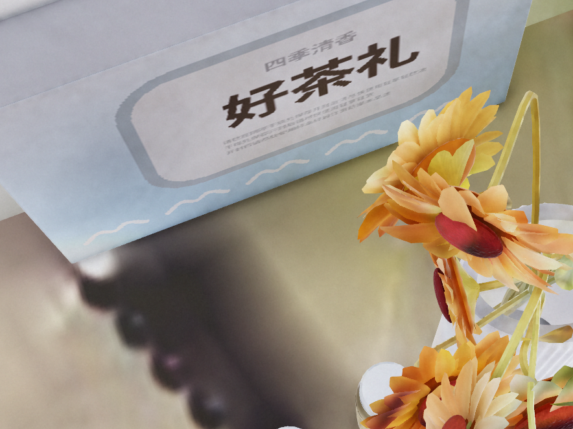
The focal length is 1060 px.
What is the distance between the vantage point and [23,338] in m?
0.754

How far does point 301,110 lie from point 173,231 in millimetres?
154

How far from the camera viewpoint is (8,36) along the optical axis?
22.12 inches

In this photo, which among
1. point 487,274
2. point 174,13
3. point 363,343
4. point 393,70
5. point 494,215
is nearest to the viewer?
point 494,215

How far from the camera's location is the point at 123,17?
56.1 centimetres

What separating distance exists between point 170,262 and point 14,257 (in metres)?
0.114

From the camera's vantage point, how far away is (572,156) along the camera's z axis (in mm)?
769

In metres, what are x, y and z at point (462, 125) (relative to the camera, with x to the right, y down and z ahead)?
(0.072, -0.037, 0.433)

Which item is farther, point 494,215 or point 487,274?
point 487,274

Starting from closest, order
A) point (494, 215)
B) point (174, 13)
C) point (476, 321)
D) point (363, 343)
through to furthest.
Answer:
point (494, 215) < point (476, 321) < point (174, 13) < point (363, 343)

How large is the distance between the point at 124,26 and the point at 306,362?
283 mm

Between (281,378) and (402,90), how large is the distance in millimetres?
212

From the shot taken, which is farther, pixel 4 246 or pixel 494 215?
pixel 4 246

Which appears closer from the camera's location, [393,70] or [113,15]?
[113,15]

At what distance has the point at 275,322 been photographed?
74.4 cm

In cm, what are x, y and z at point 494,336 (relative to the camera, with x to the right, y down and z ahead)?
(9.0, 5.3, 45.7)

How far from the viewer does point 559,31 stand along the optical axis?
805 mm

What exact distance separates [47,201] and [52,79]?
0.131 metres

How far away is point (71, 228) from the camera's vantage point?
714 mm

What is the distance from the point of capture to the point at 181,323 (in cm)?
74.9

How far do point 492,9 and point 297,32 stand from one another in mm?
135

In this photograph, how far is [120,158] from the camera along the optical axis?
0.646 m

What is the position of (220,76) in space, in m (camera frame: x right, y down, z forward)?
(-0.037, -0.078, 0.600)
